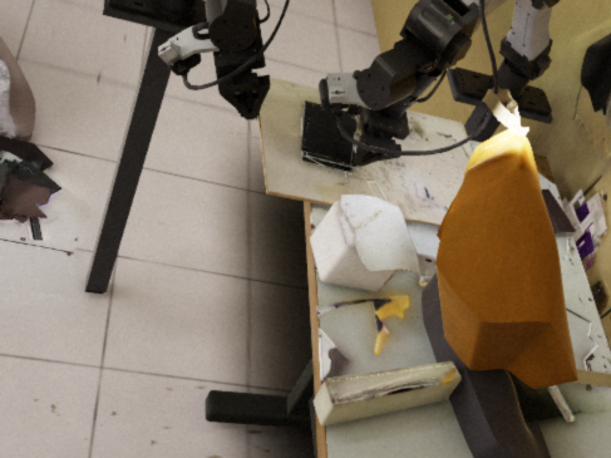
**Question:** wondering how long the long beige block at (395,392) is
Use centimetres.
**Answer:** 19.1 cm

